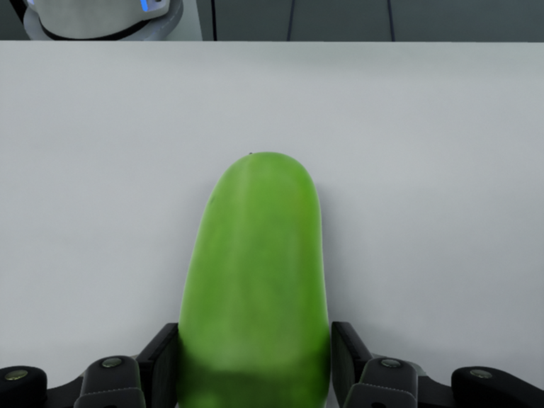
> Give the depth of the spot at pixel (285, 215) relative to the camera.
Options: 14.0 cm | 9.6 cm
14.0 cm
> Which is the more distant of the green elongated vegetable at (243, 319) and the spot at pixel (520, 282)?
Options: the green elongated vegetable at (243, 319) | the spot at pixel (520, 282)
the spot at pixel (520, 282)
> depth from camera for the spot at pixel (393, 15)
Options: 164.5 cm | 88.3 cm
164.5 cm
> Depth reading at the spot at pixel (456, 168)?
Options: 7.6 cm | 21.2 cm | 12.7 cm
21.2 cm
